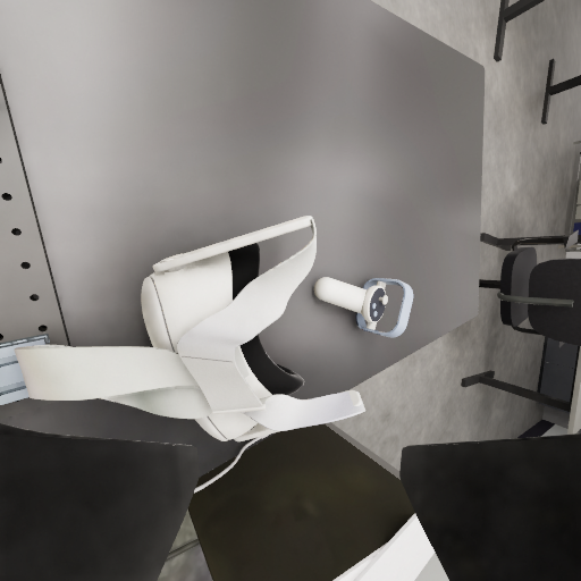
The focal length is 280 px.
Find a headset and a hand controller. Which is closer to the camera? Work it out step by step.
Headset: pixel (190, 321), depth ≈ 21.6 cm
Hand controller: pixel (359, 302), depth ≈ 39.0 cm
Compare the depths: 21.6 < 39.0
Closer: headset
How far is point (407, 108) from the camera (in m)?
0.47
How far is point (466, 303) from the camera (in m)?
0.67
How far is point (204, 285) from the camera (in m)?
0.22
